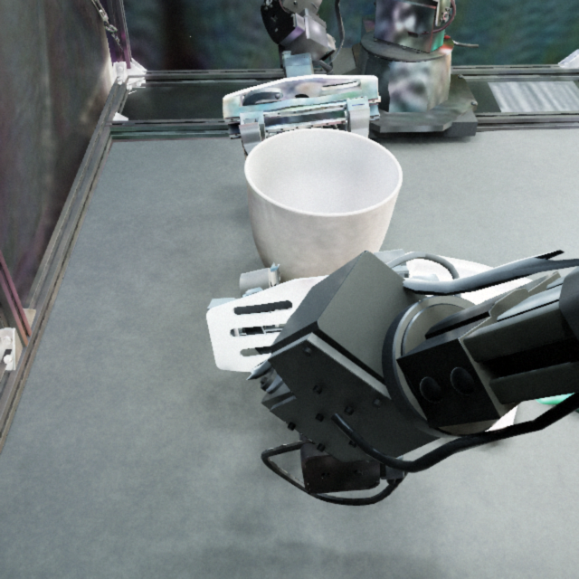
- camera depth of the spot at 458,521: 48 cm.
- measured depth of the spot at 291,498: 50 cm.
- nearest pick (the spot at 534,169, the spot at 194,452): The spot at 194,452.
